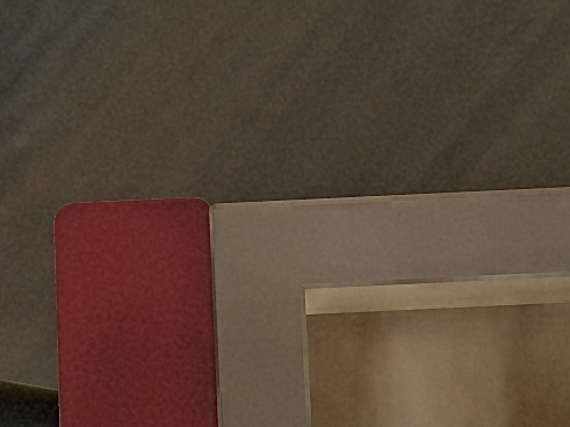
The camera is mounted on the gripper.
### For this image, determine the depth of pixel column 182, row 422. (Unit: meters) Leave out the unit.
0.065

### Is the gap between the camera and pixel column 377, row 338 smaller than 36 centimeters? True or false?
True.

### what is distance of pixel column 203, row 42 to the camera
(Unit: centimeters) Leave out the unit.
15.9

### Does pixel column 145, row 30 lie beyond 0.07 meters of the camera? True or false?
True.

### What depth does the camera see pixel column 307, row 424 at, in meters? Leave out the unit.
0.065

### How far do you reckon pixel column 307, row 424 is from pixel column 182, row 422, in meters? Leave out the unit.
0.007

